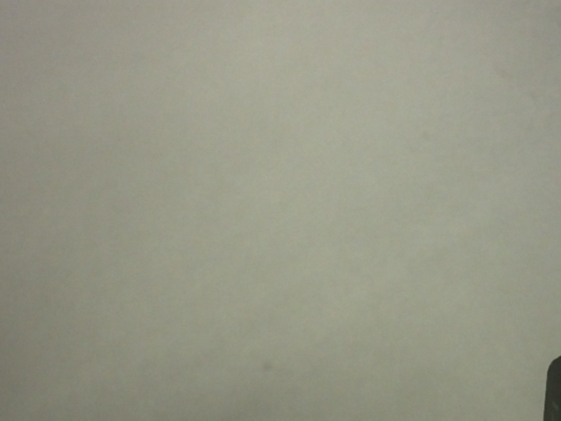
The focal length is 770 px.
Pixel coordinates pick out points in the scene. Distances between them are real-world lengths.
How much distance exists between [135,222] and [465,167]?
0.342 ft

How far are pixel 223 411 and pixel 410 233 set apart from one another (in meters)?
0.076

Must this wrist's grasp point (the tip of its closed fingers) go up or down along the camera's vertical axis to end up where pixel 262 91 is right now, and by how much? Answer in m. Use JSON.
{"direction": "up", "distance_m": 0.058}

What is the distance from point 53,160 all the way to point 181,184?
0.150 feet

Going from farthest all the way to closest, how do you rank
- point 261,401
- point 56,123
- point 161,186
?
point 56,123
point 161,186
point 261,401

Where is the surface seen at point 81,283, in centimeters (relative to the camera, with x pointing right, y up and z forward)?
(-5.8, -2.1, 22.5)

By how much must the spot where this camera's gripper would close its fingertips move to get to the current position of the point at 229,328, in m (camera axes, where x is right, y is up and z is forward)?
(-0.004, -0.016, 0.119)

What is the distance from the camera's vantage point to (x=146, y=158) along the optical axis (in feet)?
0.828

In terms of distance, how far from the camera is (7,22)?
30.0 cm

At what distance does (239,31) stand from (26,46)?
0.081 meters

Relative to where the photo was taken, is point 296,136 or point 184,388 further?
point 296,136

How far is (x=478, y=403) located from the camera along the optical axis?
0.638 feet

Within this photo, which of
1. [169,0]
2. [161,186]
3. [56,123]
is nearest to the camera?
[161,186]

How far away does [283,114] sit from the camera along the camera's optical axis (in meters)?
0.260

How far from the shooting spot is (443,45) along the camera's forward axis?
0.274 meters

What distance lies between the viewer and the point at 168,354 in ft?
0.687

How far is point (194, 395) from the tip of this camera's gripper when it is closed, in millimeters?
113

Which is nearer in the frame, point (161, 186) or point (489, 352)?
point (489, 352)

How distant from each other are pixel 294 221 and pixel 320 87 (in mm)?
58

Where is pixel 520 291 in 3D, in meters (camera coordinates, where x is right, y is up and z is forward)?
(0.067, -0.023, 0.213)

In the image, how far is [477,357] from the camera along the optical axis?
7.95 inches

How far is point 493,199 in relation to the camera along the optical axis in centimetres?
23.2

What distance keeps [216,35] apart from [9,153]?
86 millimetres

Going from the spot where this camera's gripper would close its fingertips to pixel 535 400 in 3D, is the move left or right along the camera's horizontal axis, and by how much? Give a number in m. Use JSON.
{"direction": "right", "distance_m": 0.075}

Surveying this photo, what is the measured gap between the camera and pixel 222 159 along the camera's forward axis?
0.250m

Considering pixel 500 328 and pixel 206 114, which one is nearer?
pixel 500 328

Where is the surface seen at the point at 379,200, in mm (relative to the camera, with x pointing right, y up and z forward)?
(31, 3, 235)
